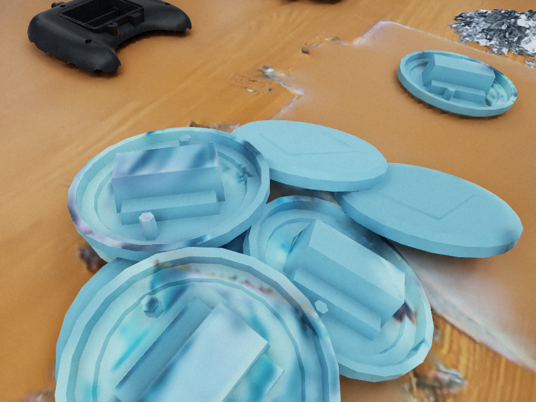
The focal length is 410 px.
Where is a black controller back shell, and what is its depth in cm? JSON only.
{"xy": [74, 38], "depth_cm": 29.3}
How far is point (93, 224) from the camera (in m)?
0.17
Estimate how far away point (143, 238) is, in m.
0.17
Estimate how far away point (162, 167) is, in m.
0.17
